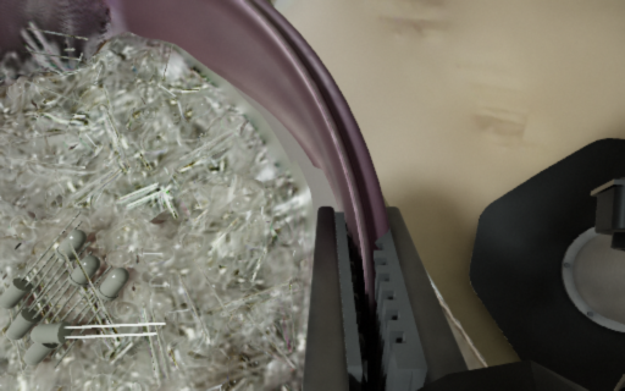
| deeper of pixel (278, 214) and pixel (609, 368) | pixel (609, 368) |
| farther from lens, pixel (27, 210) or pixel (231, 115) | pixel (27, 210) |
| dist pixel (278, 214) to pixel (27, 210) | 4 inches |
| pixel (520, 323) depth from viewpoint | 33 inches |
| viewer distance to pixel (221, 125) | 4 inches |
